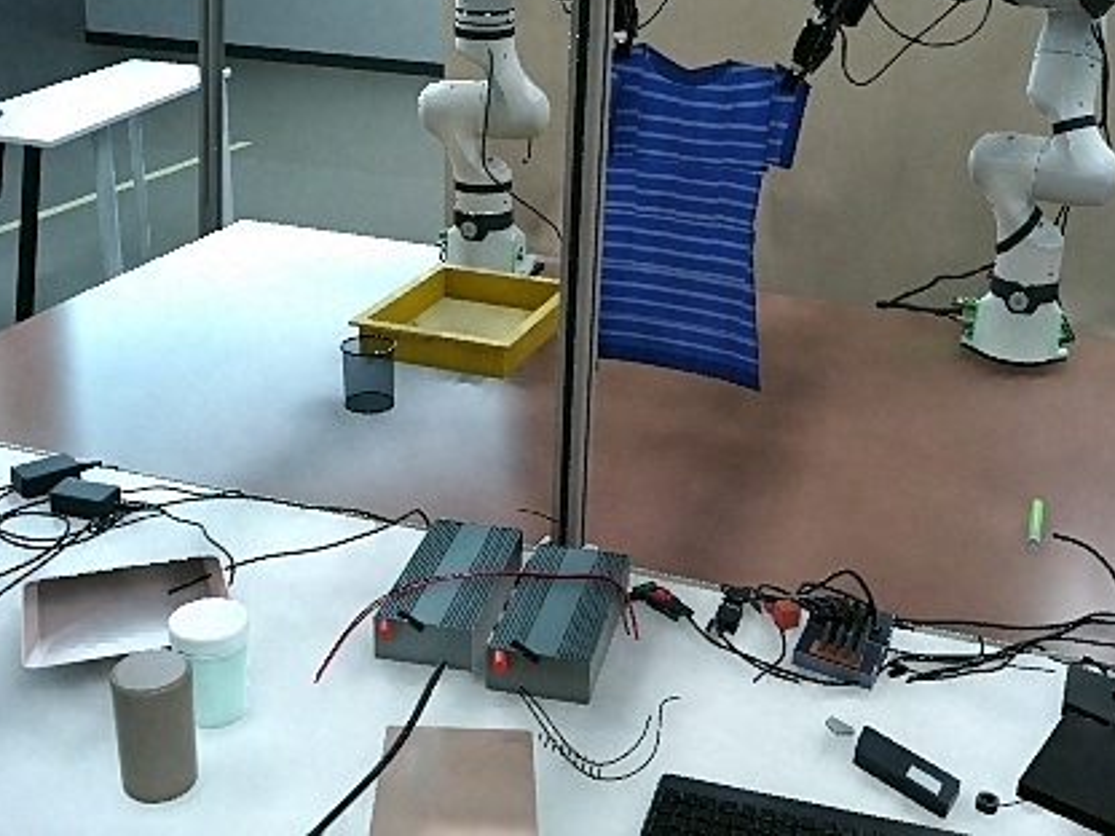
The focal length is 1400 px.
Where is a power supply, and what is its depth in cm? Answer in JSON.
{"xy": [540, 614], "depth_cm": 158.0}
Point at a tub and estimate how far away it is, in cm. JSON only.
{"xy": [446, 304], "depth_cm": 270.4}
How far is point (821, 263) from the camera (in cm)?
353.2
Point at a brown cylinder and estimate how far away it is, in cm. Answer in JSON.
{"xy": [167, 724], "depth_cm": 131.0}
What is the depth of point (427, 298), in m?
2.666
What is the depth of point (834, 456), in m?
2.131
